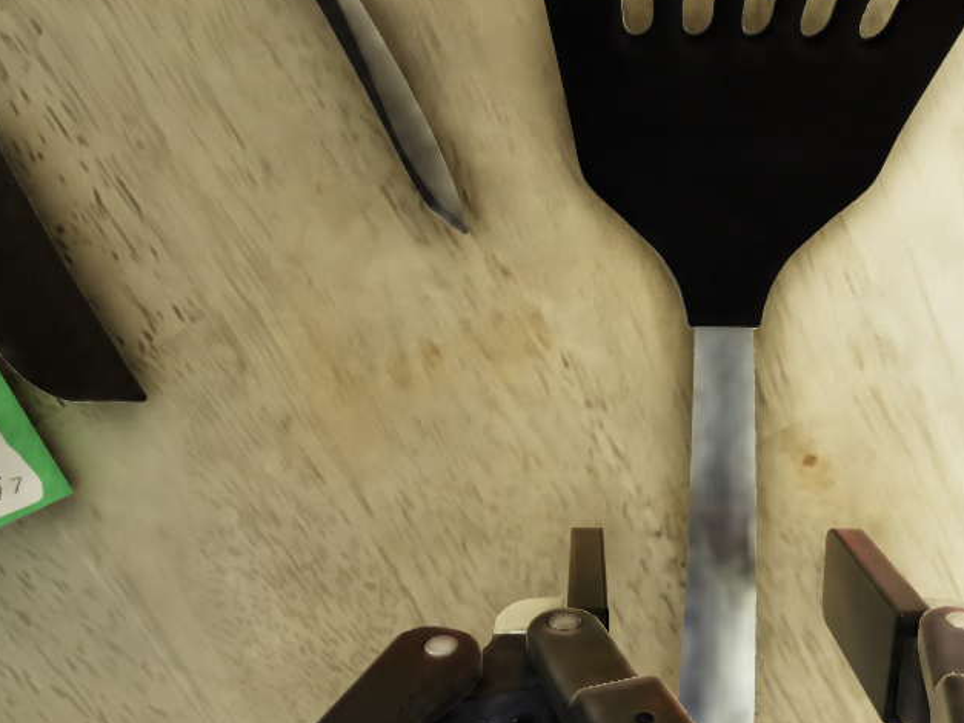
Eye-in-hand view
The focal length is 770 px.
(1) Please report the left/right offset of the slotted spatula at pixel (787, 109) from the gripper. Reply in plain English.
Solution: Around 0.5 inches to the right.
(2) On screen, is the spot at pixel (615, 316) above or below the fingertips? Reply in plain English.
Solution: In the image, the spot at pixel (615, 316) is above the fingertips.
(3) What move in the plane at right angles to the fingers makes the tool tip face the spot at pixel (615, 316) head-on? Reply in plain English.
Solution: Go 0.8 inches to the left and 2.1 inches up.
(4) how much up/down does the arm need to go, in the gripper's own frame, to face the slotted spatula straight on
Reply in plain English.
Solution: Roughly 3.7 inches up.
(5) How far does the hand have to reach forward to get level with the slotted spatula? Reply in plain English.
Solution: 0.3 inches more.
